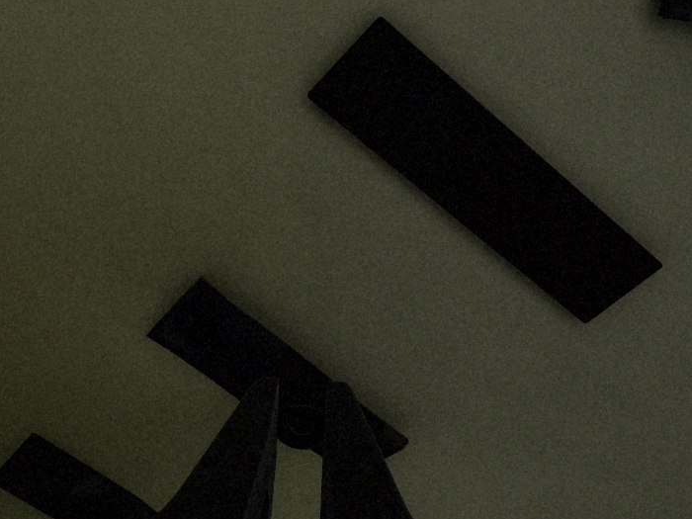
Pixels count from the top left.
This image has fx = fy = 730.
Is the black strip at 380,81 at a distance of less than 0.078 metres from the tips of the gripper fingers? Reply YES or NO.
YES.
